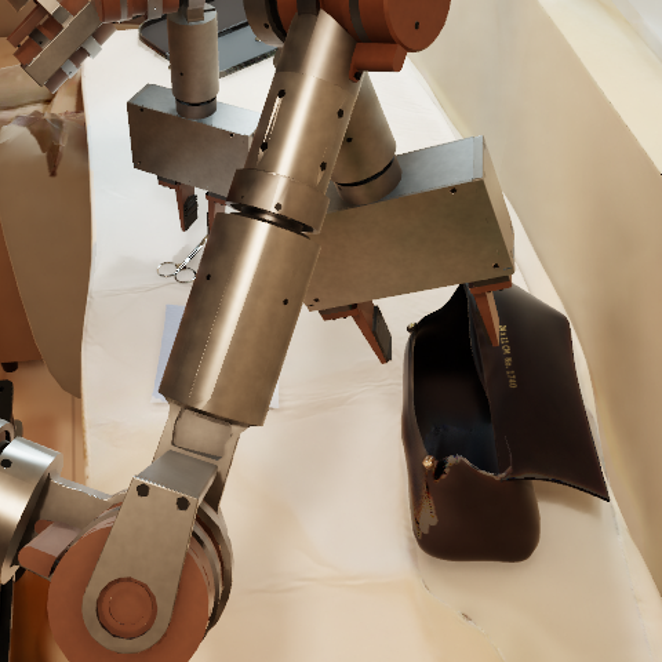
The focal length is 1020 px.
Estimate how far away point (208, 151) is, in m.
1.044
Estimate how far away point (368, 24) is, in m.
0.501
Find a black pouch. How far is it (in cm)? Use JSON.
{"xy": [522, 417], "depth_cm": 80.6}
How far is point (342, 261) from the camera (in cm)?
67.8
